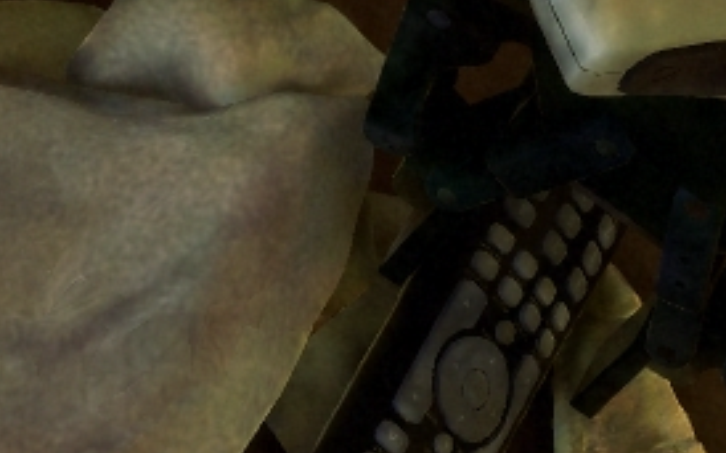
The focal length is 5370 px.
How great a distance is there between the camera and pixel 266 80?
130.5 cm

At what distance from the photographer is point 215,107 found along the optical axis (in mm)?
1300

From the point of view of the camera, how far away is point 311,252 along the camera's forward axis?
1.274 meters

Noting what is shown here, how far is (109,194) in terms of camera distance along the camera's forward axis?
4.180 feet

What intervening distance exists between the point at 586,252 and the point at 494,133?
0.073 m

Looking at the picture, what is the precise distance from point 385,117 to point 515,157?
35 mm

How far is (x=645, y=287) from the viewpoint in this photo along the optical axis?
1395mm

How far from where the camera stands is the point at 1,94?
1.298 metres

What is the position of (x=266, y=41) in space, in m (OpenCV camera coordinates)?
(-0.023, -0.045, 1.305)

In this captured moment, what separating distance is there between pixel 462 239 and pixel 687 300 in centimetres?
8.2

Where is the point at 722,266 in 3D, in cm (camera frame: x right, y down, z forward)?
(8.5, 0.9, 127.1)

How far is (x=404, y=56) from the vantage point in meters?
1.248

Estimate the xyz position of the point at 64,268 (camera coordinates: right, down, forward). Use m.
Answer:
(-0.070, 0.010, 1.270)

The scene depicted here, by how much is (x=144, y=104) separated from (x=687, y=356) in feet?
0.477

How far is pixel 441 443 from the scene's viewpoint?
1308mm

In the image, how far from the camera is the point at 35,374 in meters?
1.266
